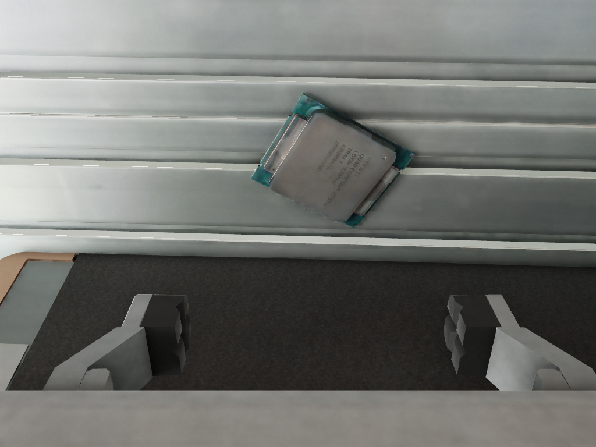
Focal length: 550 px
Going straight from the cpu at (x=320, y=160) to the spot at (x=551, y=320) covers 12.0 centimetres.
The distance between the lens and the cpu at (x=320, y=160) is 22.2 centimetres.
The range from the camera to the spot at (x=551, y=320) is 23.3 centimetres.
